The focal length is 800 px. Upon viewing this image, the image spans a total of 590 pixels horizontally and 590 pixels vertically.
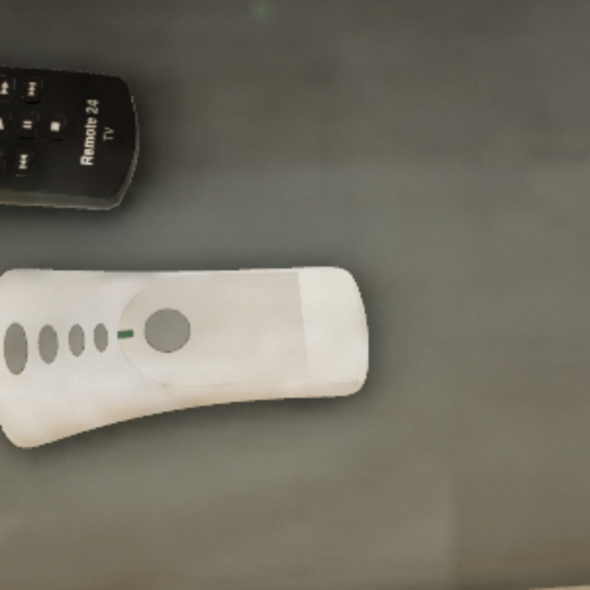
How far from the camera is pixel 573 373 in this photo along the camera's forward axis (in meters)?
0.302

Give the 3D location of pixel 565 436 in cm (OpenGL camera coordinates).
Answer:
(10.2, -5.3, -29.4)

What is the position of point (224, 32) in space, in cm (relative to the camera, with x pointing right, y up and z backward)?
(-2.8, 10.5, -34.7)

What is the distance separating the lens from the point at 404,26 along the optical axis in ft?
1.148

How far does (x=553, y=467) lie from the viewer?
290 mm

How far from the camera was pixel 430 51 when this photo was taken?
346 mm

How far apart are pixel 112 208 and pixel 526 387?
174 mm

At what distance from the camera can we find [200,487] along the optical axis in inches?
11.28

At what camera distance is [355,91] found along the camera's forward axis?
0.340 metres

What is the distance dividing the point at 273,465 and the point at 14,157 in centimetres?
14.6

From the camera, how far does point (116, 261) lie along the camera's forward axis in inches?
12.38

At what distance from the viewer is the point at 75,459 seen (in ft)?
0.949

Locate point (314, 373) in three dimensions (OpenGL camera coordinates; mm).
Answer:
(7, -28, -274)

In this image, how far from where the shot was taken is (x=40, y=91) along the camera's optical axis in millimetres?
312
